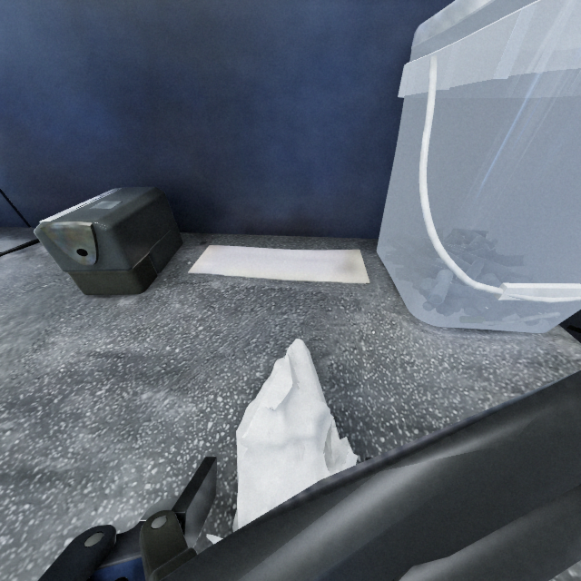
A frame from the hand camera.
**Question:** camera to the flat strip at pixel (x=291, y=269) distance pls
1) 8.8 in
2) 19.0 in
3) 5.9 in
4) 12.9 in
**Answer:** 4

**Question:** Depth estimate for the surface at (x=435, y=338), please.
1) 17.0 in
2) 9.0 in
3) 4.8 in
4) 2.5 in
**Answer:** 2

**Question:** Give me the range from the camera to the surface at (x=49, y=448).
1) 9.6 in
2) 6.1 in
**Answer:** 2

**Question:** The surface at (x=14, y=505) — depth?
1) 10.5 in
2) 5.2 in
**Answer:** 2

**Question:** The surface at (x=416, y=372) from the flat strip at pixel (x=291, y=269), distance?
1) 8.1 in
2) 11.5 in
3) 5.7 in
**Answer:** 1

